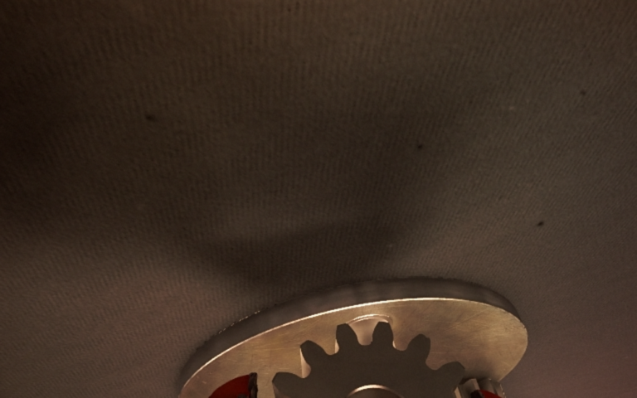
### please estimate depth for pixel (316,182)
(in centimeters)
approx. 10.6 centimeters

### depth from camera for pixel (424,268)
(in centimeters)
approx. 14.1 centimeters

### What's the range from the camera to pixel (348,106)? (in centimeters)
approx. 9.1 centimeters

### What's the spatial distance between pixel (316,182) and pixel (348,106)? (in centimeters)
approx. 2.1 centimeters

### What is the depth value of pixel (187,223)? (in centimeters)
approx. 10.9 centimeters

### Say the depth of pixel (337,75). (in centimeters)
approx. 8.6 centimeters

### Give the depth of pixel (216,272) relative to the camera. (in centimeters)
approx. 12.5 centimeters

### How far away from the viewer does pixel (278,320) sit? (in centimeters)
approx. 13.8 centimeters

